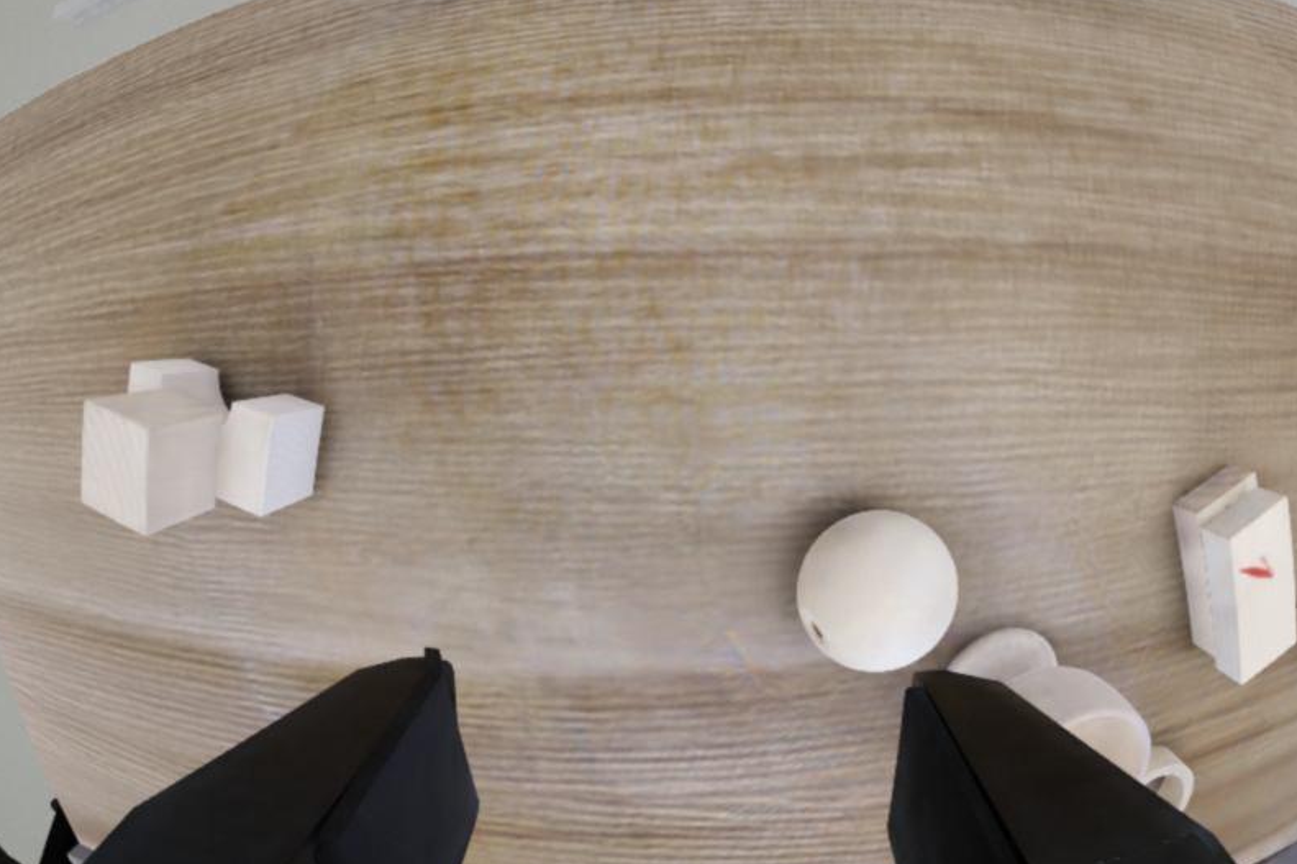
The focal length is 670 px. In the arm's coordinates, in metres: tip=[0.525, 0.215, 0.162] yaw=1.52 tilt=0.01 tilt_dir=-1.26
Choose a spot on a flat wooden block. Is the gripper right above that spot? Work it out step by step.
Flat wooden block: at (1260, 602)
Where the gripper would land: (694, 513)
Gap right in the picture ≈ 0.181 m
Gap up in the picture ≈ -0.031 m
Picture right, in the arm's axes = (cos(yaw), sin(yaw)) = (cos(1.52), sin(1.52)) = (0.051, 0.999)
Picture up, in the arm's axes = (-sin(yaw), cos(yaw)) = (-0.999, 0.051)
Move = gap right · picture right + gap up · picture up = 0.181 · (0.051, 0.999) + (-0.031) · (-0.999, 0.051) = (0.040, 0.179) m
Goal = tip + move = (0.525, 0.215) + (0.040, 0.179) = (0.565, 0.394) m
Distance to move = √(0.040² + 0.179²) = 0.183 m
Lined up (within 0.02 m)? 0.183 ≥ 0.02, so no
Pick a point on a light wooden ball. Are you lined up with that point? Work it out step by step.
Light wooden ball: at (891, 595)
Where the gripper would land: (694, 513)
Gap right in the picture ≈ 0.046 m
Gap up in the picture ≈ -0.009 m
Picture right, in the arm's axes = (cos(yaw), sin(yaw)) = (cos(1.52), sin(1.52)) = (0.051, 0.999)
Picture up, in the arm's axes = (-sin(yaw), cos(yaw)) = (-0.999, 0.051)
Move = gap right · picture right + gap up · picture up = 0.046 · (0.051, 0.999) + (-0.009) · (-0.999, 0.051) = (0.011, 0.045) m
Goal = tip + move = (0.525, 0.215) + (0.011, 0.045) = (0.536, 0.260) m
Distance to move = √(0.011² + 0.045²) = 0.046 m
Lined up (within 0.02 m)? 0.046 ≥ 0.02, so no
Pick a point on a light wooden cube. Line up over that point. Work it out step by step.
Light wooden cube: at (131, 435)
Where the gripper would land: (694, 513)
Gap right in the picture ≈ -0.136 m
Gap up in the picture ≈ 0.028 m
Picture right, in the arm's axes = (cos(yaw), sin(yaw)) = (cos(1.52), sin(1.52)) = (0.051, 0.999)
Picture up, in the arm's axes = (-sin(yaw), cos(yaw)) = (-0.999, 0.051)
Move = gap right · picture right + gap up · picture up = -0.136 · (0.051, 0.999) + 0.028 · (-0.999, 0.051) = (-0.035, -0.134) m
Goal = tip + move = (0.525, 0.215) + (-0.035, -0.134) = (0.490, 0.081) m
Distance to move = √((-0.035)² + (-0.134)²) = 0.138 m
Lined up to begin with (within 0.02 m)? 0.138 ≥ 0.02, so no
